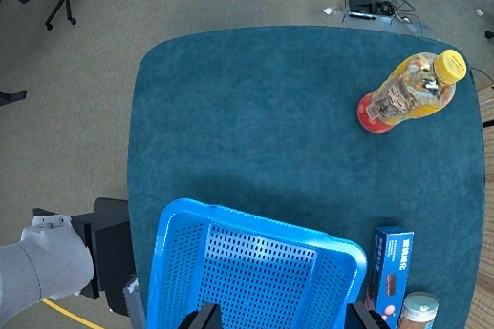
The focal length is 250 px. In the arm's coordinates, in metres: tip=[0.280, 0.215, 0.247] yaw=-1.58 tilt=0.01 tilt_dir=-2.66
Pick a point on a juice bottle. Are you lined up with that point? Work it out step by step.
Juice bottle: at (391, 103)
Where the gripper would land: (280, 235)
Gap right in the image: about 0.132 m
Gap up in the image: about 0.155 m
Image right, in the arm's axes = (cos(yaw), sin(yaw)) = (cos(-1.58), sin(-1.58)) = (-0.009, -1.000)
Image up, in the arm's axes = (-sin(yaw), cos(yaw)) = (1.000, -0.009)
Move = gap right * image right + gap up * image up = 0.132 * (-0.009, -1.000) + 0.155 * (1.000, -0.009) = (0.154, -0.133) m
Target = tip + move = (0.280, 0.215) + (0.154, -0.133) = (0.434, 0.082) m
Length of the move = sqrt(0.154^2 + (-0.133)^2) = 0.203 m
Lined up (within 0.02 m)? 0.203 >= 0.02, so no
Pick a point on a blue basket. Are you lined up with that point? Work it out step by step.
Blue basket: at (348, 254)
Where the gripper would land: (280, 235)
Gap right in the image: about 0.082 m
Gap up in the image: about -0.027 m
Image right, in the arm's axes = (cos(yaw), sin(yaw)) = (cos(-1.58), sin(-1.58)) = (-0.009, -1.000)
Image up, in the arm's axes = (-sin(yaw), cos(yaw)) = (1.000, -0.009)
Move = gap right * image right + gap up * image up = 0.082 * (-0.009, -1.000) + (-0.027) * (1.000, -0.009) = (-0.028, -0.082) m
Target = tip + move = (0.280, 0.215) + (-0.028, -0.082) = (0.252, 0.133) m
Length of the move = sqrt((-0.028)^2 + (-0.082)^2) = 0.087 m
Lined up (within 0.02 m)? 0.087 >= 0.02, so no
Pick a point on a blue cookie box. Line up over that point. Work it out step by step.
Blue cookie box: at (383, 283)
Where the gripper would land: (280, 235)
Gap right in the image: about 0.160 m
Gap up in the image: about -0.104 m
Image right, in the arm's axes = (cos(yaw), sin(yaw)) = (cos(-1.58), sin(-1.58)) = (-0.009, -1.000)
Image up, in the arm's axes = (-sin(yaw), cos(yaw)) = (1.000, -0.009)
Move = gap right * image right + gap up * image up = 0.160 * (-0.009, -1.000) + (-0.104) * (1.000, -0.009) = (-0.105, -0.159) m
Target = tip + move = (0.280, 0.215) + (-0.105, -0.159) = (0.175, 0.056) m
Length of the move = sqrt((-0.105)^2 + (-0.159)^2) = 0.191 m
Lined up before moving (within 0.02 m)? 0.191 >= 0.02, so no
